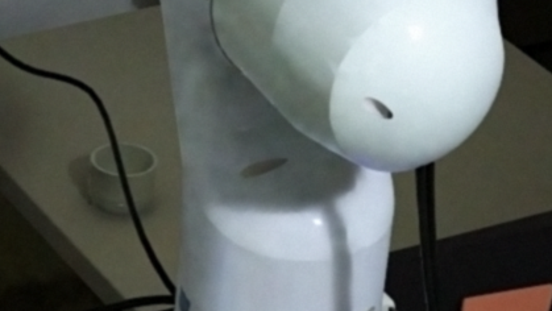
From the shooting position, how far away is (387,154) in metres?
1.154

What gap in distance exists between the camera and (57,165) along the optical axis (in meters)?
2.398

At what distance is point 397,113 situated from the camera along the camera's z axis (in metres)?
1.136

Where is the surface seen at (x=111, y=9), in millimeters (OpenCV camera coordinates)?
(-192, -170, 2895)

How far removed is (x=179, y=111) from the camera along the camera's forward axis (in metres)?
1.273

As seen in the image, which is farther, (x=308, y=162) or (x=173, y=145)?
(x=173, y=145)

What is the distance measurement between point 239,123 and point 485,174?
120.6 cm

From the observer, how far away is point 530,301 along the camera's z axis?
68.25 inches

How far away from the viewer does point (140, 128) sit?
2473 mm

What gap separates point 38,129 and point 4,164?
0.248ft

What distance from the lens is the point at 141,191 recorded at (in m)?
2.317

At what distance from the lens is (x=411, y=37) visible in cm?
112.8

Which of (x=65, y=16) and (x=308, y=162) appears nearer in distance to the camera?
(x=308, y=162)

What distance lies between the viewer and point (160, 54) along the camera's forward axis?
260.9 cm

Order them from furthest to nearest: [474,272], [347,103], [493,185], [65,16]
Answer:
[65,16]
[493,185]
[474,272]
[347,103]

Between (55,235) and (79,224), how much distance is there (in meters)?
0.024

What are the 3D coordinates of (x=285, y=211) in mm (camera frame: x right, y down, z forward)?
(5, 28, 1254)

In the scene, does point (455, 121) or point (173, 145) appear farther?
point (173, 145)

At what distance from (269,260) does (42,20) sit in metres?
1.633

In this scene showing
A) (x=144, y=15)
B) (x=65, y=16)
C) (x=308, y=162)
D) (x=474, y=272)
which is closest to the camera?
(x=308, y=162)

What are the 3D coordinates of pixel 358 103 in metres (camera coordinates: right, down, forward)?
(0.038, -0.024, 1.134)

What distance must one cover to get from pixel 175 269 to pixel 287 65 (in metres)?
1.116

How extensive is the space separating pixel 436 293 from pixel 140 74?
1381 mm
